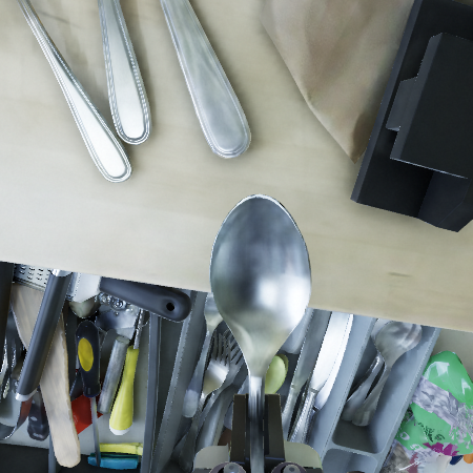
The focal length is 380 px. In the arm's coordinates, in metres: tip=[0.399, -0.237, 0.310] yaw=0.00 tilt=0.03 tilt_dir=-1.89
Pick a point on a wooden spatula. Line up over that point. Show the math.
Wooden spatula: at (68, 436)
Going straight down, the gripper lands at: (255, 248)
Gap right in the picture ≈ -0.195 m
Gap up in the picture ≈ -0.190 m
Picture right, in the arm's axes = (cos(yaw), sin(yaw)) = (cos(0.00), sin(0.00)) = (1.000, 0.000)
Picture up, in the arm's axes = (-sin(yaw), cos(yaw)) = (0.000, 1.000)
Move = gap right × picture right + gap up × picture up = -0.195 × (1.000, 0.000) + (-0.190) × (0.000, 1.000) = (-0.195, -0.190) m
Target = tip + move = (0.399, -0.237) + (-0.195, -0.190) = (0.204, -0.427) m
Distance to move = √((-0.195)² + (-0.190)²) = 0.272 m
Lined up before moving (within 0.02 m)? 0.272 ≥ 0.02, so no
